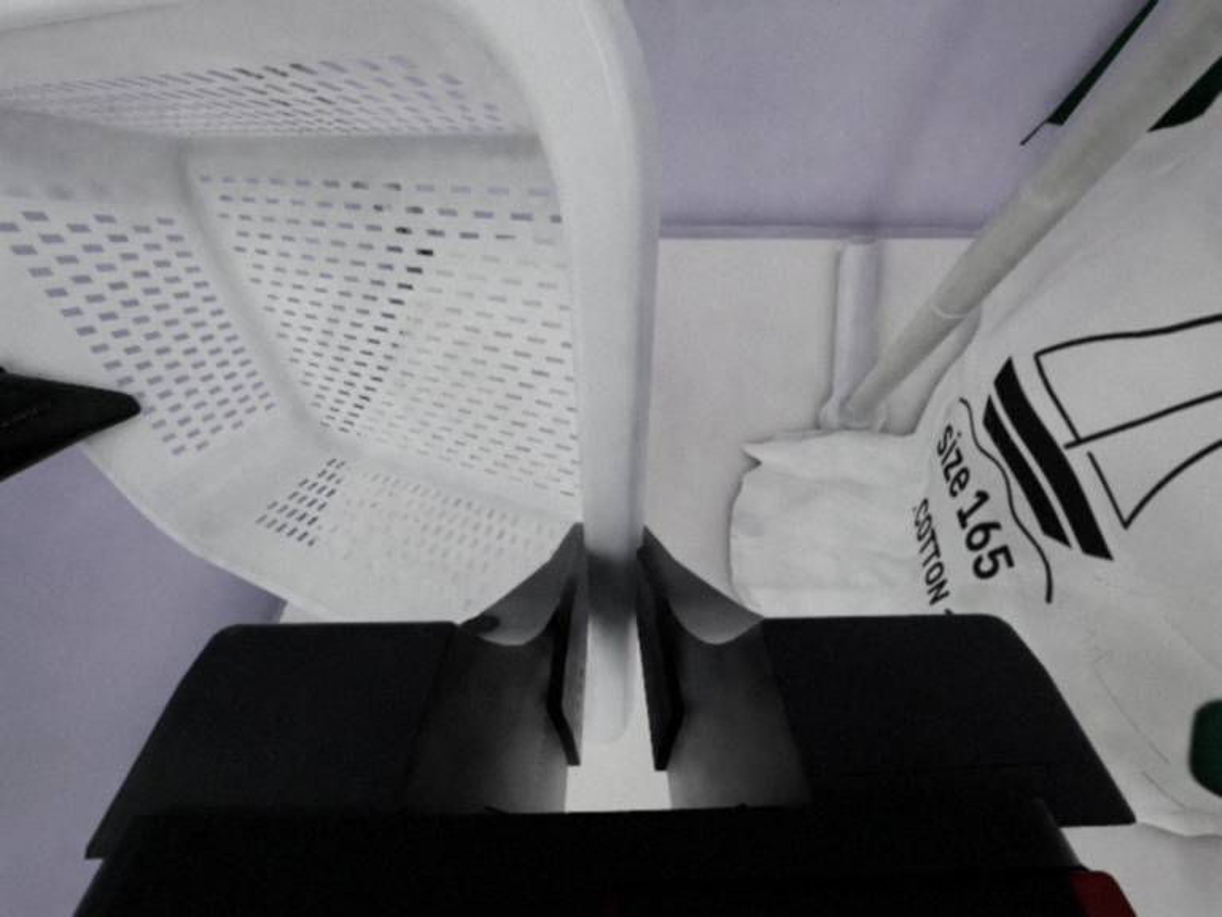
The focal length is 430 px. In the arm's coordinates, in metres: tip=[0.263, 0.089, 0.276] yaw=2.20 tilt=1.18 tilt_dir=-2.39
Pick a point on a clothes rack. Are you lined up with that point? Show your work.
Clothes rack: pixel (1122, 97)
Spot straight below the gripper: (699, 572)
Gap right in the picture ~ 0.166 m
Gap up in the picture ~ 0.114 m
Picture right, in the arm's axes = (cos(yaw), sin(yaw)) = (cos(2.20), sin(2.20)) = (-0.589, 0.808)
Picture up, in the arm's axes = (-sin(yaw), cos(yaw)) = (-0.808, -0.589)
Move = gap right * picture right + gap up * picture up = 0.166 * (-0.589, 0.808) + 0.114 * (-0.808, -0.589) = (-0.190, 0.067) m
New position = tip + move = (0.263, 0.089) + (-0.190, 0.067) = (0.073, 0.156) m
Distance to move = sqrt((-0.190)**2 + 0.067**2) = 0.201 m
Lined up (within 0.02 m)? 0.201 >= 0.02, so no
